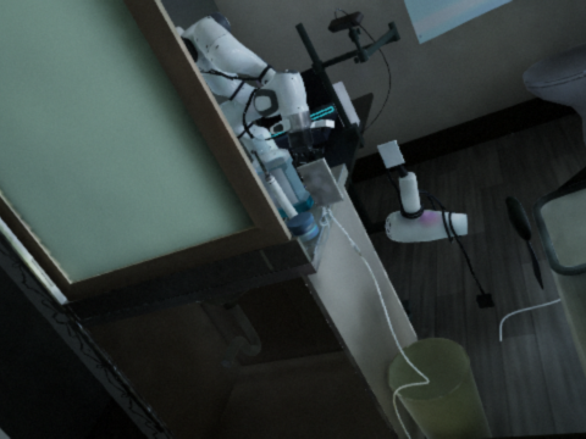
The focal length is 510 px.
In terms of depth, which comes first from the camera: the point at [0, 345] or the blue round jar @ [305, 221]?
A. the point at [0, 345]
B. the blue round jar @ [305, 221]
B. the blue round jar @ [305, 221]
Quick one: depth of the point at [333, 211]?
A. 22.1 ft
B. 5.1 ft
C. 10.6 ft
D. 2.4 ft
B. 5.1 ft
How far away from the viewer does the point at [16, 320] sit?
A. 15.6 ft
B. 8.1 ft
B. 8.1 ft
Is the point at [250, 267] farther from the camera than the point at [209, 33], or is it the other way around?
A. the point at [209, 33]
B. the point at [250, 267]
A. the point at [209, 33]
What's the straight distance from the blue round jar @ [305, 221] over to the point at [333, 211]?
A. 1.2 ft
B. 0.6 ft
B. 0.6 ft
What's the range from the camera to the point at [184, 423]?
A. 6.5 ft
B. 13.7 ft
A. 6.5 ft
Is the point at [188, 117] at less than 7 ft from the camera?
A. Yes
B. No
A. Yes
